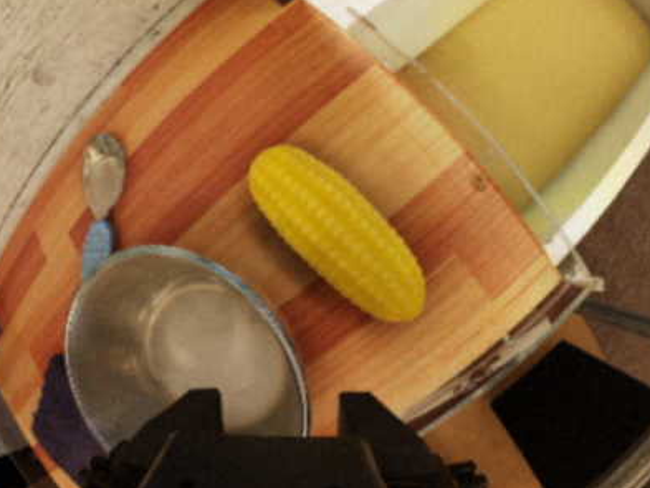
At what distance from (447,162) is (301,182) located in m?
0.068

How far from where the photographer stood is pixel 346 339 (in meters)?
0.152

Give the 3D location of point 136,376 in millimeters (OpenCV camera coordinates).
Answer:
(-101, 73, 160)

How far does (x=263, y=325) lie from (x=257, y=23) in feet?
0.513

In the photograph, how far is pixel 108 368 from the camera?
0.480 ft

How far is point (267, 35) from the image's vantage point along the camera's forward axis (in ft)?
0.517

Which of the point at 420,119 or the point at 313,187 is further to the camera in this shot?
the point at 420,119

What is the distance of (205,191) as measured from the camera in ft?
0.531

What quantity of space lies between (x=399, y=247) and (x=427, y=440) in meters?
0.503

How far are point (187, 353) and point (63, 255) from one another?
0.108m

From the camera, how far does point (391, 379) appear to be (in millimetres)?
150

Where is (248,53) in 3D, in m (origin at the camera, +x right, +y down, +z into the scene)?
(-0.038, -0.099, 0.159)

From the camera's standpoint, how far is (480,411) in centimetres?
47.6

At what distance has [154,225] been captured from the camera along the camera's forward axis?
166 mm

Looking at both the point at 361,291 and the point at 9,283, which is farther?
the point at 9,283

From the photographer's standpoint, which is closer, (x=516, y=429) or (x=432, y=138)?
(x=432, y=138)

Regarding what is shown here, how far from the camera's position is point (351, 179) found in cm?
15.2
